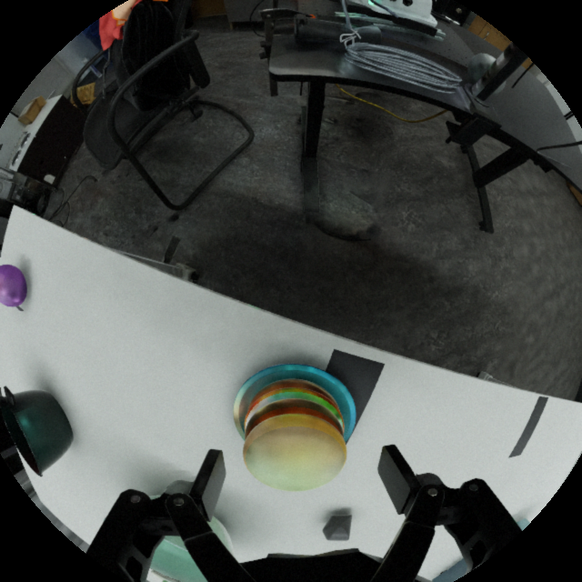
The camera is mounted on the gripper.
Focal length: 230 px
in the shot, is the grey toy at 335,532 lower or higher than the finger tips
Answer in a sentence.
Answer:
In the shot, the grey toy at 335,532 appears lower than the finger tips.
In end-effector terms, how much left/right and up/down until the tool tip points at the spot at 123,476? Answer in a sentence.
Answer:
Getting the TCP in line with the spot at 123,476 takes 22.8 centimetres left and 15.0 centimetres down.
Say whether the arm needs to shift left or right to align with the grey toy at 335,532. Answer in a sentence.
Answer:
Horizontally, the grey toy at 335,532 is offset from the gripper to the right.
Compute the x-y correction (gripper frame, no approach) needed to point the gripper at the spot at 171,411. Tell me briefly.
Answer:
Move 11.9 centimetres left and 1.9 centimetres down.
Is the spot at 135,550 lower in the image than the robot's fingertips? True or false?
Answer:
True.
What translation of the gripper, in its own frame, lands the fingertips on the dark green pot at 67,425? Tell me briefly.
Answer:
You'd move 31.3 centimetres left, 9.0 centimetres down and 5.5 centimetres forward.
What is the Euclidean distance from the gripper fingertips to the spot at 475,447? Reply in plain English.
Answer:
Straight-line range from the fingertips to the spot at 475,447: 25.0 centimetres.
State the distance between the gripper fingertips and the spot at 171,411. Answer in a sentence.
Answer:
The distance separating the spot at 171,411 from the fingertips is 13.5 centimetres.
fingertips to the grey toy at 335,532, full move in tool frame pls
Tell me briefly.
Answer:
You'd move 3.9 centimetres right, 15.8 centimetres down and 2.8 centimetres forward.
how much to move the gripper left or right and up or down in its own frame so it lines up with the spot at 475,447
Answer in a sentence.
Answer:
It's 22.1 centimetres right and 10.1 centimetres down in the gripper's frame.
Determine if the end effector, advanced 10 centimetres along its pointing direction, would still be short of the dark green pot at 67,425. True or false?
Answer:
False
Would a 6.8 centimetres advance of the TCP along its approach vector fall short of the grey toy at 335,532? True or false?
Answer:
False
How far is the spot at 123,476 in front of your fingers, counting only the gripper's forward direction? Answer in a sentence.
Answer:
Counting only the direction the gripper points, the spot at 123,476 is ahead of the jaw tips by 6.0 centimetres.
